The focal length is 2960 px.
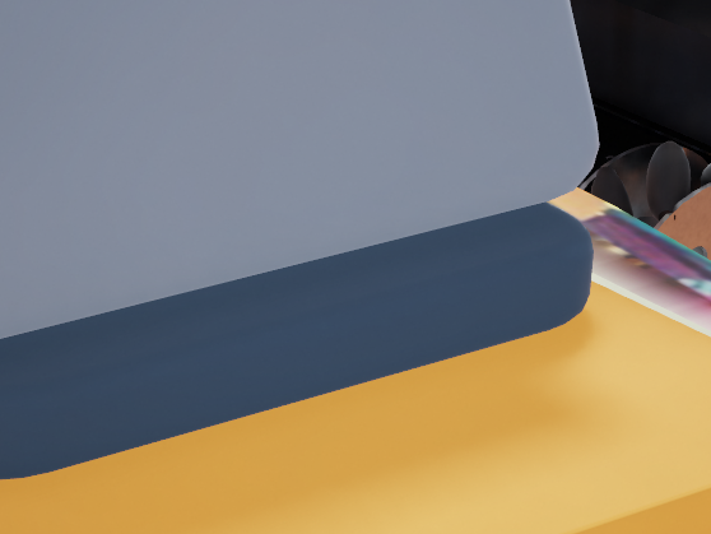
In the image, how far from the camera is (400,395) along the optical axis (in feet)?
3.634

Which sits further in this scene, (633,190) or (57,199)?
(633,190)

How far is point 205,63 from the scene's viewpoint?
3.478ft

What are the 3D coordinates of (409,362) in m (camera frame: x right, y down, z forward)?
(0.020, 0.036, 1.118)

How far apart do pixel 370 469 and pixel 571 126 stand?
194mm

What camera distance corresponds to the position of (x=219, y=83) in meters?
1.065

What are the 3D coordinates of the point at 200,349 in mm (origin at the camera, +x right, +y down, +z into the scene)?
(-55, 29, 1053)

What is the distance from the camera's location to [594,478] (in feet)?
3.449

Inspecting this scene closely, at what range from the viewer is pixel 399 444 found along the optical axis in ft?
3.507

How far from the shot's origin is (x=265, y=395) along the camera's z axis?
1076mm

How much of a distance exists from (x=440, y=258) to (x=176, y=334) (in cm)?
12.9

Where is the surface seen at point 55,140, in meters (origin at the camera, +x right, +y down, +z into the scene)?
(-0.104, -0.044, 1.024)

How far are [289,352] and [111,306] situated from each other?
6.8 centimetres

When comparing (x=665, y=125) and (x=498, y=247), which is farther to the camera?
(x=665, y=125)

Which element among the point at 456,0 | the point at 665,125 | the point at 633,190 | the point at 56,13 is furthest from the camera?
the point at 665,125

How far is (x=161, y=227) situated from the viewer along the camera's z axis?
1.054m

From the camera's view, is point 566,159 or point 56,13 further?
point 566,159

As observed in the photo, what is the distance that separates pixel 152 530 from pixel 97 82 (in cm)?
15.9

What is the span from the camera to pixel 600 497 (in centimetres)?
103.8

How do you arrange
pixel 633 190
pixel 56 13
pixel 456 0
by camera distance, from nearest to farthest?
pixel 56 13
pixel 456 0
pixel 633 190

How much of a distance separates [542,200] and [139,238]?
0.203 metres

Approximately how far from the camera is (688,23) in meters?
2.071

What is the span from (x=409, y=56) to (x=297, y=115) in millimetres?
57
